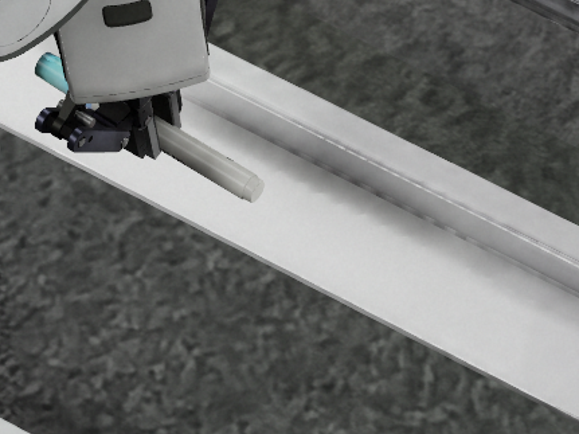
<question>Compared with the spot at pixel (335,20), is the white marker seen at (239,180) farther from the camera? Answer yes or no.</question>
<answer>No.</answer>
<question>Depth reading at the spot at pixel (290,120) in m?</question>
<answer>1.80</answer>
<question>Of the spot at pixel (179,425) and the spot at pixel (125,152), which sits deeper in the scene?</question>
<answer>spot at pixel (179,425)</answer>
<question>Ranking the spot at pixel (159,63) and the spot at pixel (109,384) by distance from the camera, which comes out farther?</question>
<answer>spot at pixel (109,384)</answer>
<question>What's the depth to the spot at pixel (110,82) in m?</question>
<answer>1.48</answer>
